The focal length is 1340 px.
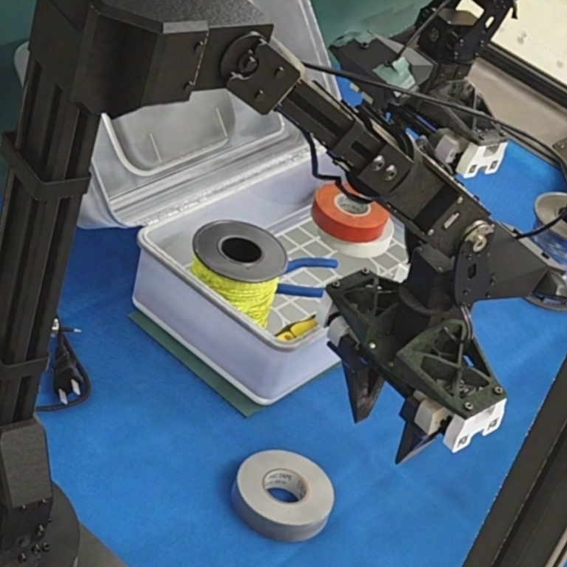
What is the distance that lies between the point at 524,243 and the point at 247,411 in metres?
0.266

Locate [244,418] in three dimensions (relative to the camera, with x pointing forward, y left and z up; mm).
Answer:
(1077, 31, -108)

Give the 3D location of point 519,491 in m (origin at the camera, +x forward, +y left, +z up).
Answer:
(0.336, -0.059, -0.052)

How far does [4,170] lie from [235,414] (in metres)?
0.336

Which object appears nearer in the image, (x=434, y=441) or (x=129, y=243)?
(x=434, y=441)

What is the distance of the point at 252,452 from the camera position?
3.442 feet

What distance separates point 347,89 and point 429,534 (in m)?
0.661

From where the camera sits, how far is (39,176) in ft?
2.089

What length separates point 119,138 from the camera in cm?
120.0

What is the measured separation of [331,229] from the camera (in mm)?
1258

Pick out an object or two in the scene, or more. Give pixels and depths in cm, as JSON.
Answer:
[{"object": "black cord", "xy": [62, 366], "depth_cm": 104.8}, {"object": "gray tape roll", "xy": [262, 476], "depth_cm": 100.4}]

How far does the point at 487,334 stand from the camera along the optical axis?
124.3 cm

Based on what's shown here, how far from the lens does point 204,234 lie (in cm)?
110.6

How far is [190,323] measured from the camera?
109.9 centimetres

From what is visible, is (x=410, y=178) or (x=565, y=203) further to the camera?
(x=565, y=203)

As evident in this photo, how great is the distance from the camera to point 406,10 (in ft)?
5.470

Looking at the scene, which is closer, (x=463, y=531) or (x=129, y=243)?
(x=463, y=531)

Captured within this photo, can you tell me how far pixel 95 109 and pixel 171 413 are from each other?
493 millimetres
